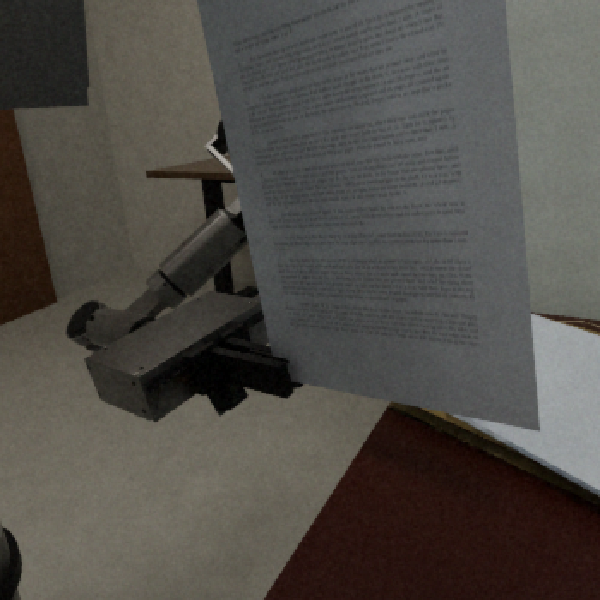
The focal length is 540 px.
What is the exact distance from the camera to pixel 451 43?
0.845ft

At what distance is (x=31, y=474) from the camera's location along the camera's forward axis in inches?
65.41

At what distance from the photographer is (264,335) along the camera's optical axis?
0.53 meters

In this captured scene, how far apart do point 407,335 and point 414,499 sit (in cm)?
11.4

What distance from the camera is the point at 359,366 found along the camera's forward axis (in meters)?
0.37

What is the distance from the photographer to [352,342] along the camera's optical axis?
371 millimetres

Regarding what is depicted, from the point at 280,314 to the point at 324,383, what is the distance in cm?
6.1

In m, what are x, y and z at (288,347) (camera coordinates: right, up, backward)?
(-0.006, -0.035, -0.418)

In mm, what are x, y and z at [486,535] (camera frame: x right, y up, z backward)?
(116, -144, -325)

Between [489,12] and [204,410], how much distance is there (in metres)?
1.77

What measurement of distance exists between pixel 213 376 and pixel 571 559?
296 millimetres

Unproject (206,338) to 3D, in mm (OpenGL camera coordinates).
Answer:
(-78, -32, -478)

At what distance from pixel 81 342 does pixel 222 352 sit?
23.2cm

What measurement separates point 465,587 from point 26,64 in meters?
0.37

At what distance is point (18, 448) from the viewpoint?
1.79m

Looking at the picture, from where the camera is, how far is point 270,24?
32.9cm

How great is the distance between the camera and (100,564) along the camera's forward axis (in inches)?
51.82

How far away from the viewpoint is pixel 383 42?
282 mm
